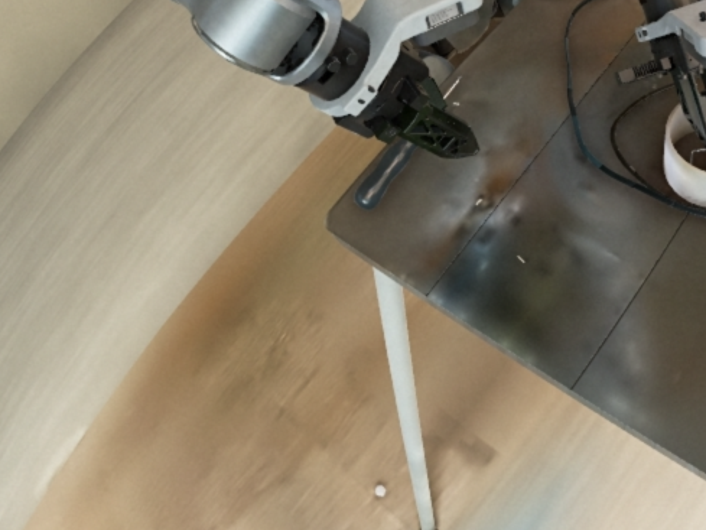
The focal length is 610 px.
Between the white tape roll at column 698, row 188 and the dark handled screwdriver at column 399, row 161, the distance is 26.9 centimetres.
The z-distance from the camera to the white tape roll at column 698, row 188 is 41.3 centimetres.
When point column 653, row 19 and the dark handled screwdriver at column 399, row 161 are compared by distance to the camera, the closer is point column 653, row 19.
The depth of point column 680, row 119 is 44.0 centimetres.
